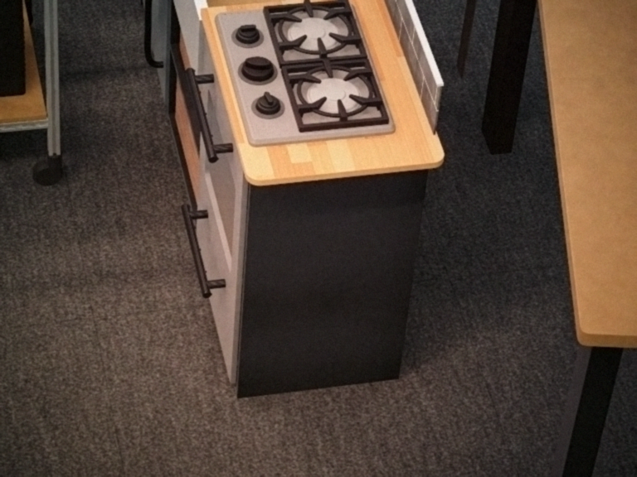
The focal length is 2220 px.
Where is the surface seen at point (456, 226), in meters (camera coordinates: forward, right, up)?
(3.826, 0.237, 0.021)

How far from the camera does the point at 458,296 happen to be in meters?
3.710

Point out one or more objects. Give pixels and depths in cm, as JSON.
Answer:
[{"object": "knob", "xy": [270, 102], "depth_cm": 318.4}]

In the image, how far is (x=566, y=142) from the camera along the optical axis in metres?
2.929

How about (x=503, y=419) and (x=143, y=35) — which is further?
(x=143, y=35)

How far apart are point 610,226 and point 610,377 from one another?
193mm

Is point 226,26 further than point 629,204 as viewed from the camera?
Yes

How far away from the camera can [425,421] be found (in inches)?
138.30

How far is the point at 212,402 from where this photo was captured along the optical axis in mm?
3512

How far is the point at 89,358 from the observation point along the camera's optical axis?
3558mm

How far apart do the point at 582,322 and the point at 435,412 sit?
853 millimetres

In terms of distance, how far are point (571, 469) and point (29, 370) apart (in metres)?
1.006

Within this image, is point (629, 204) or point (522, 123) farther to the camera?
point (522, 123)

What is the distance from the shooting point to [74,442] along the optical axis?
3436mm

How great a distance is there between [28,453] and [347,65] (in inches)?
30.49

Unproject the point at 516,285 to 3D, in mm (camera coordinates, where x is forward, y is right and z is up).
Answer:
(3737, 332, -79)

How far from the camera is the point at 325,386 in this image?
11.631 ft

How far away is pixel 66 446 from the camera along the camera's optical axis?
3429mm
